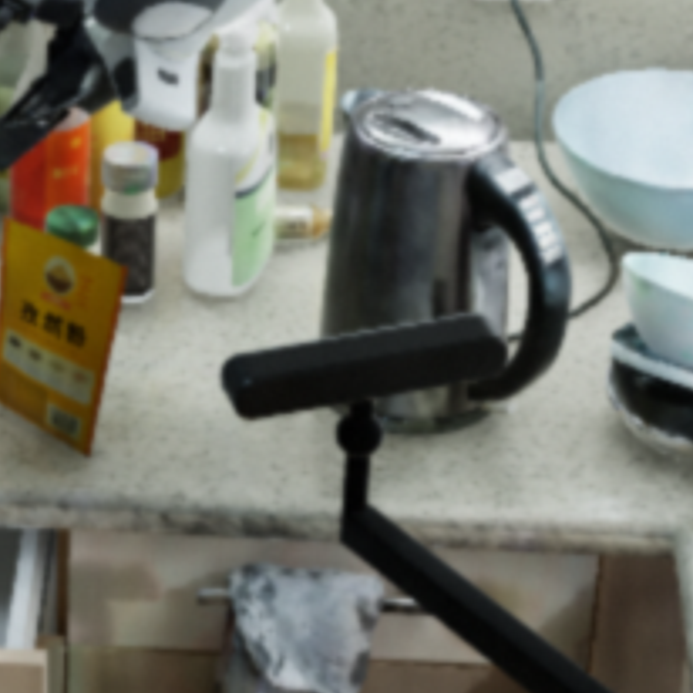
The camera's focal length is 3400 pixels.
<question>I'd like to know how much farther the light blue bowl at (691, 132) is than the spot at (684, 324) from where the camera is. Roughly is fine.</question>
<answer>0.4 m.</answer>
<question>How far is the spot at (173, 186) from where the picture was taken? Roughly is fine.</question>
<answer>3.0 m.</answer>
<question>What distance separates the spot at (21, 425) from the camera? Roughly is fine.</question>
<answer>2.7 m.</answer>
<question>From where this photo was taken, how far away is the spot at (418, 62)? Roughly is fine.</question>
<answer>3.1 m.</answer>
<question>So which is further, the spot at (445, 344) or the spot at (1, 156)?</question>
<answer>The spot at (1, 156).</answer>
